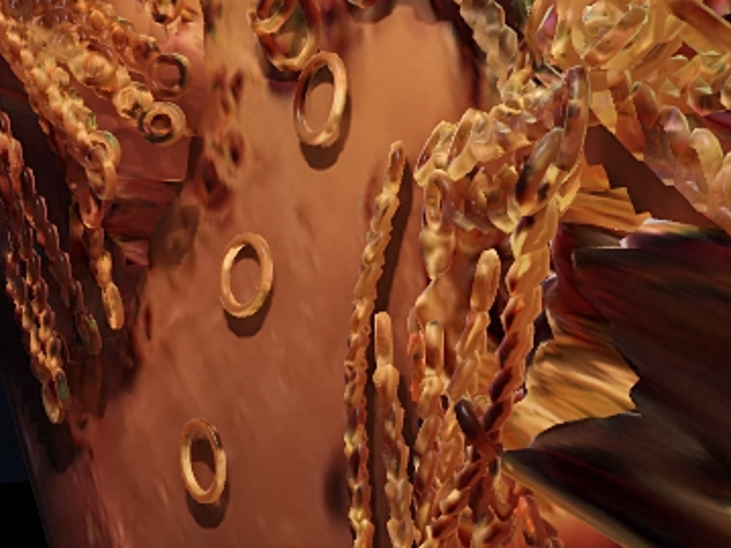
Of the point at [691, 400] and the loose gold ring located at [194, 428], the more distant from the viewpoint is the loose gold ring located at [194, 428].
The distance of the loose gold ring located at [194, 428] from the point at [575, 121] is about 26.7 centimetres.
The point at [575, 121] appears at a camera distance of 30.2 centimetres.
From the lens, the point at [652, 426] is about 32.8 centimetres away.
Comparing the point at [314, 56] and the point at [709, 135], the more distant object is the point at [314, 56].
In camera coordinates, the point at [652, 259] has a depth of 30.0 centimetres.
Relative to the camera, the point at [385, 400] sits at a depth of 44.7 centimetres.
